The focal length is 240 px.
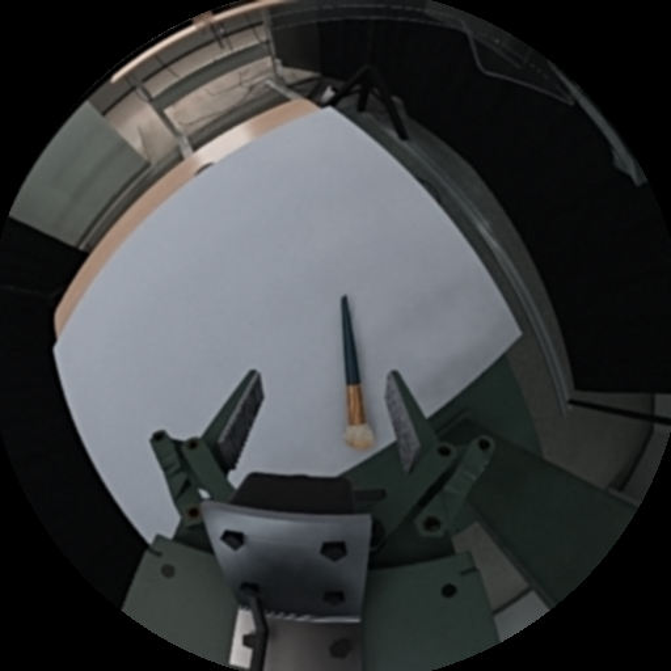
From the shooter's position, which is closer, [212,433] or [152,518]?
[212,433]

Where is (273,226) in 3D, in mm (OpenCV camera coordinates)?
(-81, -142, 283)

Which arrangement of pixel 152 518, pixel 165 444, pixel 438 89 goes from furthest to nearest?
pixel 438 89, pixel 152 518, pixel 165 444

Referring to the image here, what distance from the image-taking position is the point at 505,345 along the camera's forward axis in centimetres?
27.1

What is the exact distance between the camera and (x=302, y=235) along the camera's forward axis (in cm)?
28.1

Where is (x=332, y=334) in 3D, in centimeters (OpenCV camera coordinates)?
(-0.4, -0.1, 27.5)

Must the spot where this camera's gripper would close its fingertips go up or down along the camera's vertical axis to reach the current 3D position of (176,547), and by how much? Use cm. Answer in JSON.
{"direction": "down", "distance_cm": 2.9}

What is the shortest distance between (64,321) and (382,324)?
0.690 m

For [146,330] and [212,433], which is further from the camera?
[146,330]

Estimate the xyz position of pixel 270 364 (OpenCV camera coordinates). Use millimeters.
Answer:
(-76, 35, 274)

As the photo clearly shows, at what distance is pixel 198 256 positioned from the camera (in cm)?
28.3

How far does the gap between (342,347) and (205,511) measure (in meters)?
0.249

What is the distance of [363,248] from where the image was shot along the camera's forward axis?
0.916 ft

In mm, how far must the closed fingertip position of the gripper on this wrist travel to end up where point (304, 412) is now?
120

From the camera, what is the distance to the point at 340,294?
27.7 centimetres

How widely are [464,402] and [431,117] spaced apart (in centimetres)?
140.5

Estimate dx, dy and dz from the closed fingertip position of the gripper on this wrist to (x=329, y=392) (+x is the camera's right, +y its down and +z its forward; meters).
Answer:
(0.001, 0.036, 0.101)

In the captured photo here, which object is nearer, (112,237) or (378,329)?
(378,329)

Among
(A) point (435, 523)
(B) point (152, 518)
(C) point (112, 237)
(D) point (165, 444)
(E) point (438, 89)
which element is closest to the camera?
(A) point (435, 523)

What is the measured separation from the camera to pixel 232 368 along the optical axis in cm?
27.4

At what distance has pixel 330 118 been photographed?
0.961 ft

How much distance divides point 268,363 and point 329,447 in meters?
0.125

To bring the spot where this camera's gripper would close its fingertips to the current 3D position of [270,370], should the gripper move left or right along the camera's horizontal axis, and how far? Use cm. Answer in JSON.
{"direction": "left", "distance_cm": 6.8}

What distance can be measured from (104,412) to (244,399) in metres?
0.408

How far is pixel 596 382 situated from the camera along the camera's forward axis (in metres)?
0.681

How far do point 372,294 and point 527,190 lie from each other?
112.0cm

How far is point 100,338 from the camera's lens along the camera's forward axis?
0.920 feet
